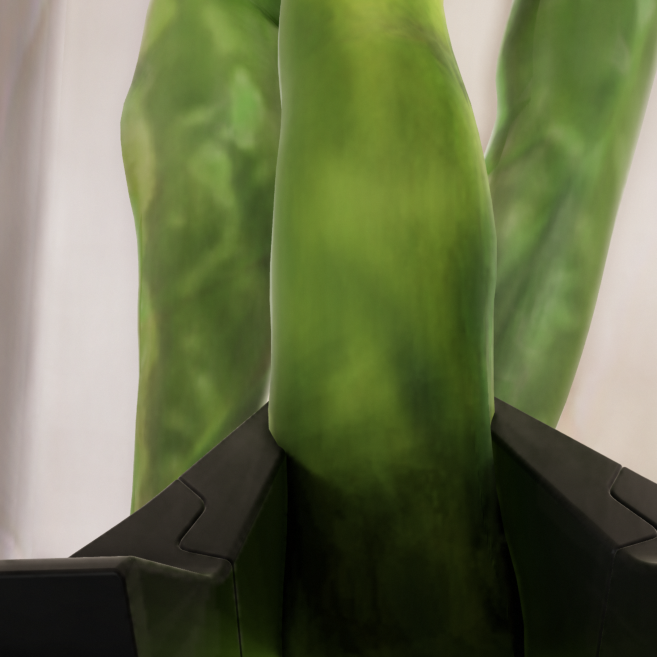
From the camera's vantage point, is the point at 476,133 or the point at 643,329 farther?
the point at 643,329

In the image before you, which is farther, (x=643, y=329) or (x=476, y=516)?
(x=643, y=329)

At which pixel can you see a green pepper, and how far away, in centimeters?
(386,93), 7.8 centimeters

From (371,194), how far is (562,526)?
0.130 ft

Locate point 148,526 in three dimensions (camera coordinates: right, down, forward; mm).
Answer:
(-17, 19, 68)

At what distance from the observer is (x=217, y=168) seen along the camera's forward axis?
155mm

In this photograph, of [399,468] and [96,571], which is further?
[399,468]

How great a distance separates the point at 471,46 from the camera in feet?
0.594

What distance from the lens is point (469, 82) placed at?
18.0 centimetres

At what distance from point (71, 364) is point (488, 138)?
12.1 centimetres

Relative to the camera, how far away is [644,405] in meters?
0.169

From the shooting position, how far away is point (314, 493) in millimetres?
83

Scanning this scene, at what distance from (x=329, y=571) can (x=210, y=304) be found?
84mm

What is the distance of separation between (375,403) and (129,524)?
0.028m

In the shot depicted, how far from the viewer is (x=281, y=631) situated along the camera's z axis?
0.281 ft

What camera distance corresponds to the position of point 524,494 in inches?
3.17

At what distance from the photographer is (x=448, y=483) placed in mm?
78

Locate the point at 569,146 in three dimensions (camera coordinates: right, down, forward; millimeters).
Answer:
(50, -38, 148)
